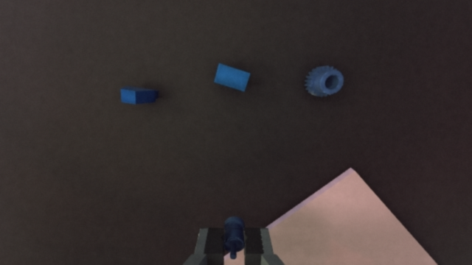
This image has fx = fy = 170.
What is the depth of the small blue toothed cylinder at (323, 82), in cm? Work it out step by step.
True size ~ 2.2 cm
Opposite edges: (321, 66), (326, 96)
Apparent size = sqrt((326 - 321)**2 + (96 - 66)**2) = 30 px
Distance = focal length * true size / apparent size = 170 * 2.2 / 30 = 12.5 cm
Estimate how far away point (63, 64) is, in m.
0.129
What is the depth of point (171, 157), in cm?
15.5
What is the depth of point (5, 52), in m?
0.127
